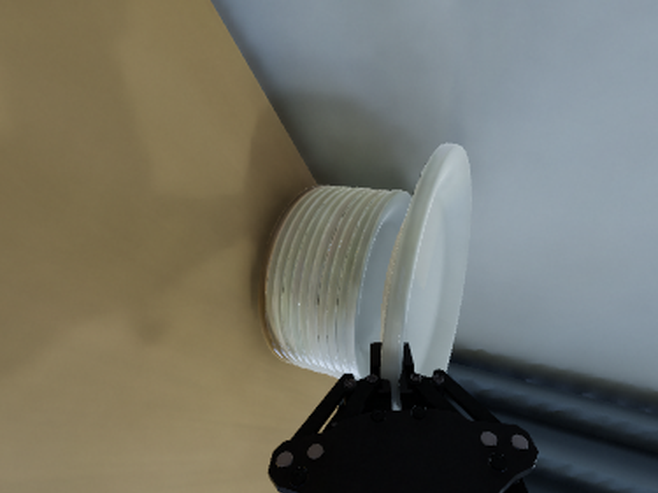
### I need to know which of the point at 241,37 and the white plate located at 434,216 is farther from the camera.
the point at 241,37

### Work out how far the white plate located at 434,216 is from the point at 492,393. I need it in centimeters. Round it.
67 centimeters

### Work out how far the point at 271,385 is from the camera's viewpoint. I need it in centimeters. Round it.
35 centimeters

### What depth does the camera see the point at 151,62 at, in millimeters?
217 millimeters

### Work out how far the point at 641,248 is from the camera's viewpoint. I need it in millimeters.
281 millimeters

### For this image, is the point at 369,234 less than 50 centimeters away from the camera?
yes

